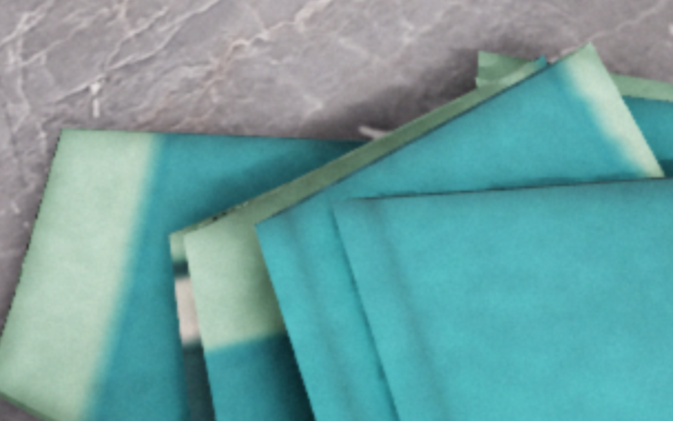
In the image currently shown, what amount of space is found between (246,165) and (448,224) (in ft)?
0.158

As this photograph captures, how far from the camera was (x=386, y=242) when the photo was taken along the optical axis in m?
0.135

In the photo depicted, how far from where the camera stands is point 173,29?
184 millimetres

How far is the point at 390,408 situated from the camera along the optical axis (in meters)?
0.130

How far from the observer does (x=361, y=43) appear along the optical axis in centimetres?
19.0

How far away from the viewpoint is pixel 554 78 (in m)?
0.161

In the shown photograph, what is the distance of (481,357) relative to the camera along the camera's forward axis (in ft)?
0.434

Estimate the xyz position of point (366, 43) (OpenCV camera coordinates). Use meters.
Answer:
(0.007, -0.040, 0.190)

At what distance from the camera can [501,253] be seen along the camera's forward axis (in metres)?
0.139

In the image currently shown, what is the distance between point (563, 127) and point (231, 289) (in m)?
0.070

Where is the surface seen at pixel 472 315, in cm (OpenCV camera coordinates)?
(2.1, 1.7, 13.4)

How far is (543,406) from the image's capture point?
5.19 inches

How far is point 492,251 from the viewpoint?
0.139 m

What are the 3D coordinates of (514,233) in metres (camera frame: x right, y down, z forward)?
(0.029, 0.004, 0.141)

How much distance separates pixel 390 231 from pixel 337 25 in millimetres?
73
